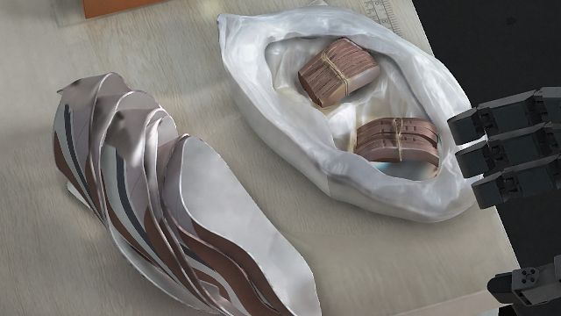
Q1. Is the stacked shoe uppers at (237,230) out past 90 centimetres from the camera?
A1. Yes.

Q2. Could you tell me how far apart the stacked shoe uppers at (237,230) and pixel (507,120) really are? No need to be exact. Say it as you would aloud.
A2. Thirty centimetres.

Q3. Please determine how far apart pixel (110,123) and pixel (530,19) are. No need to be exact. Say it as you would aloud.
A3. Eighty-seven centimetres.

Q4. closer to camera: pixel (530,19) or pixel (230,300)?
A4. Pixel (230,300).

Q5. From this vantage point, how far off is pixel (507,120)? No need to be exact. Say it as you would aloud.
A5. Two hundred eight centimetres.

